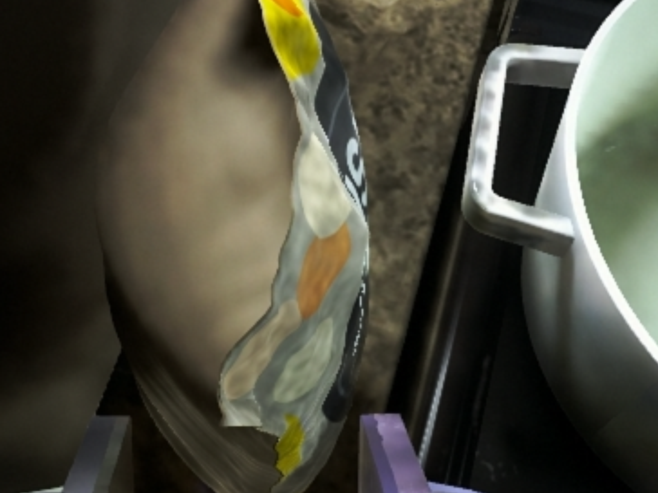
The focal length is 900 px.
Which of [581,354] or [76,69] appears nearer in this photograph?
[76,69]

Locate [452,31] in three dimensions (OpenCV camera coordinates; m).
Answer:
(0.077, -0.136, 0.582)

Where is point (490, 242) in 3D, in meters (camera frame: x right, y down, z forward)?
(0.075, -0.002, 0.430)

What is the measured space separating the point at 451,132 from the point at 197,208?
1.030 feet

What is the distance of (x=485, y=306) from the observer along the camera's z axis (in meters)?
0.416

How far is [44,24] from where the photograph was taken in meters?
0.252

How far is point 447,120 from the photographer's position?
54.9cm

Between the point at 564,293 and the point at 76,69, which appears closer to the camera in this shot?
the point at 76,69

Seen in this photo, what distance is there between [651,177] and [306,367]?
11.36 inches

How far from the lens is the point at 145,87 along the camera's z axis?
301mm

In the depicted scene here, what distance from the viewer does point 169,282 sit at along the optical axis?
0.848 ft

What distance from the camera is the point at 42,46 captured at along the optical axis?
25.5 centimetres

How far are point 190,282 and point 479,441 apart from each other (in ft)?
0.624

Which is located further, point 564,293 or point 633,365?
point 564,293

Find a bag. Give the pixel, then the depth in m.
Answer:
[259, 396], 0.199 m

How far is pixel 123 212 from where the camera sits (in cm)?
28.0

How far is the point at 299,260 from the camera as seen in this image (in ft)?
0.640

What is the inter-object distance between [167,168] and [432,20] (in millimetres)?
355
